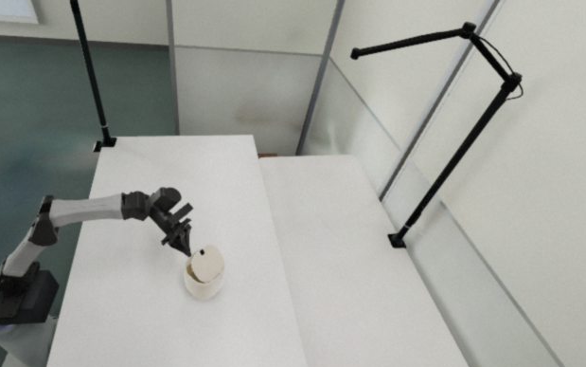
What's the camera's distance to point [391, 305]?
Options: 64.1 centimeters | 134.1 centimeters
134.1 centimeters
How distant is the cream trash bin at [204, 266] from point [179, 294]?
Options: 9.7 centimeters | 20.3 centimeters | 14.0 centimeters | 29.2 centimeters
20.3 centimeters
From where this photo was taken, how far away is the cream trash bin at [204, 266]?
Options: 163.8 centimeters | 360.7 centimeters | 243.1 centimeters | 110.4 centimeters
110.4 centimeters
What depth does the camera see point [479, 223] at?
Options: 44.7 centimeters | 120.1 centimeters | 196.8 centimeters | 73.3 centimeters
120.1 centimeters
